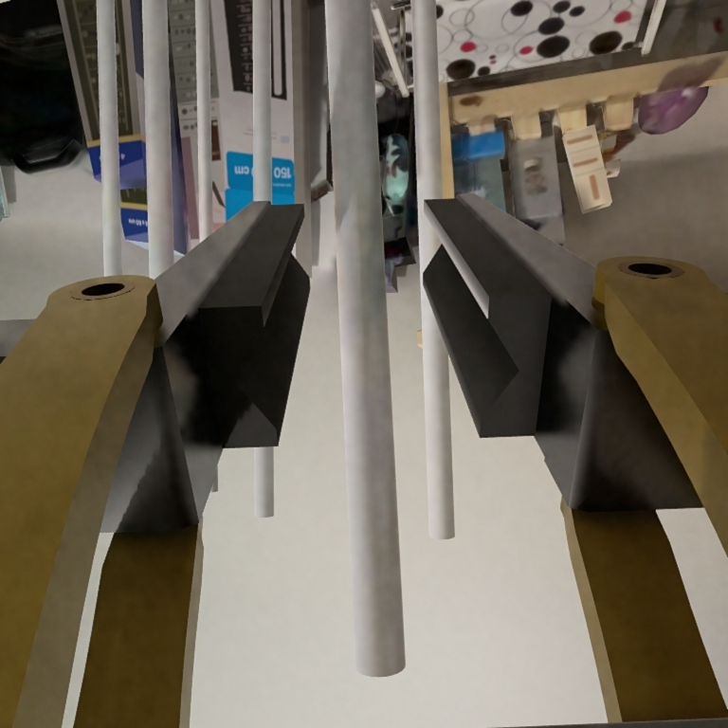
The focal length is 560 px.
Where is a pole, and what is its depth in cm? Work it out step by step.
Position in the image: (354, 88)
Opposite edges: (340, 339), (388, 337)
Size in the image = √((388 - 340)² + (339 - 337)²) = 48 px
Physical size ≈ 1.1 cm
Distance = focal length × physical size / size in the image = 560 × 1.1 / 48 = 12.8 cm
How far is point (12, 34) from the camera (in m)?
1.469
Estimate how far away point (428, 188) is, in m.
0.257
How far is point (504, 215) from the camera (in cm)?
10.4
